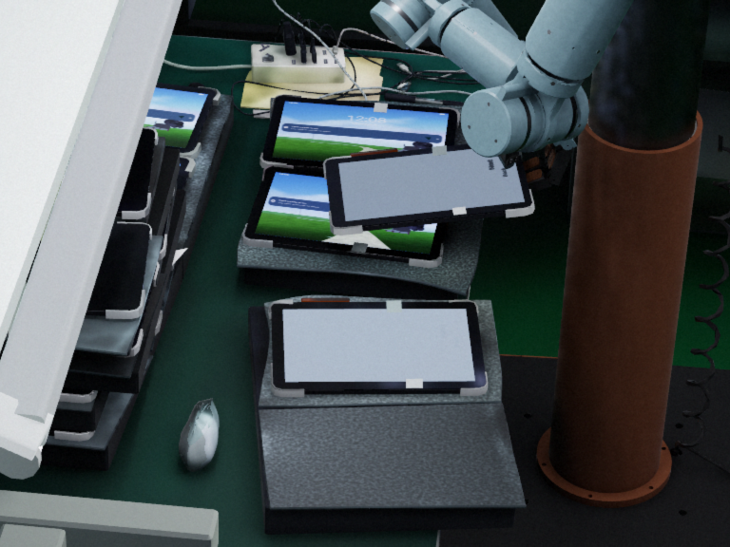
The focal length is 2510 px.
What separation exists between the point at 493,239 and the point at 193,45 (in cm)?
107.5

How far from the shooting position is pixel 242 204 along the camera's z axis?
10.521 ft

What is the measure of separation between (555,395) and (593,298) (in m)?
0.219

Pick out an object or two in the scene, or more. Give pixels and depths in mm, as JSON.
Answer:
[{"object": "grey foam tray", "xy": [290, 266], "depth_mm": 3021}, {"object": "white power strip", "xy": [263, 64], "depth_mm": 3423}]

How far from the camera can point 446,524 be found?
2716 mm

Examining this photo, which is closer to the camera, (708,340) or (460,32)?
(460,32)

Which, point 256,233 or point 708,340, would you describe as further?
point 708,340

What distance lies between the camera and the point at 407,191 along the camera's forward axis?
3.042m

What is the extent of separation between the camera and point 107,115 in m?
1.834

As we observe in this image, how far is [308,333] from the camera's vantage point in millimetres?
2906

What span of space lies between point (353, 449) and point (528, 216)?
5.910 ft

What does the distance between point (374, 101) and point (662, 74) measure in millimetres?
420

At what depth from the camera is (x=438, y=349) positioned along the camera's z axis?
113.74 inches

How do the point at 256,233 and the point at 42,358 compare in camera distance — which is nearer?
the point at 42,358

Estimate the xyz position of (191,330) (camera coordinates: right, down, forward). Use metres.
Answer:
(-0.207, 0.067, 2.994)

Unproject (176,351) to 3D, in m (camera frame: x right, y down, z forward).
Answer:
(-0.222, 0.092, 2.960)

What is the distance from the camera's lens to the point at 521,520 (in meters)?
3.455

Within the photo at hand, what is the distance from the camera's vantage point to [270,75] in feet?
11.248
